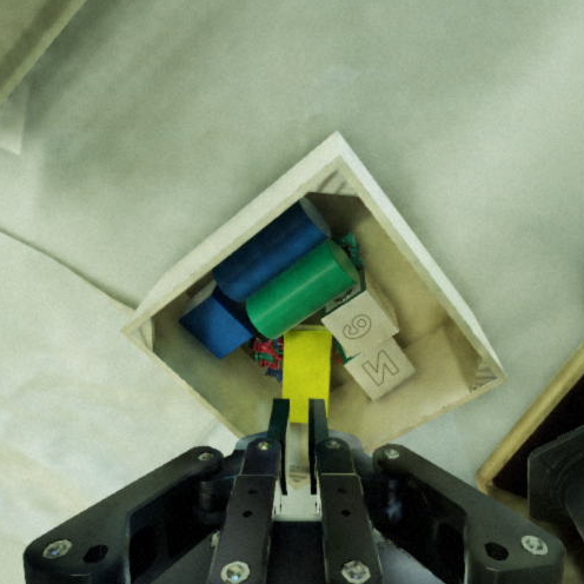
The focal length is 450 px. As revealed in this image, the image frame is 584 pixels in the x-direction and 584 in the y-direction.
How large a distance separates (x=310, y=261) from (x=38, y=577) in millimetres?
157

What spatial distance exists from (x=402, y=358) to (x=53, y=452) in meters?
0.256

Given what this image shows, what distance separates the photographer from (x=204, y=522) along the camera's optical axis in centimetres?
14.6

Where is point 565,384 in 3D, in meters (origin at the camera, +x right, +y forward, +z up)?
(0.164, 0.265, -0.055)

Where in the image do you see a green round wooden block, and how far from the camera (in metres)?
(323, 277), 0.219 metres

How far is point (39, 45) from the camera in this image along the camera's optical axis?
0.139 meters

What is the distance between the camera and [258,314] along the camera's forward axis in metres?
0.234

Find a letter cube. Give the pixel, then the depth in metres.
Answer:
[376,378], 0.245 metres

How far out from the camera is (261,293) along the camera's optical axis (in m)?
0.236

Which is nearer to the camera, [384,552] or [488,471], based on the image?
[384,552]

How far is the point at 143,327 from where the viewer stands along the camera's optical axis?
21.0cm

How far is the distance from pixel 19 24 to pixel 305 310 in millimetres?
158

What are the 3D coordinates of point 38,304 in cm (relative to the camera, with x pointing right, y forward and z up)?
(-15.7, 28.2, -0.7)

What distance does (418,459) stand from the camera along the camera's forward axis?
0.143m

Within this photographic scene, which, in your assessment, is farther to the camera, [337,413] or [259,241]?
[337,413]

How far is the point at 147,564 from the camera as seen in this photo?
5.14 inches

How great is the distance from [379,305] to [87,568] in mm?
163

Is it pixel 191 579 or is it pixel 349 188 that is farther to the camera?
pixel 349 188

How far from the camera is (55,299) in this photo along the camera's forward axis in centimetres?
27.9
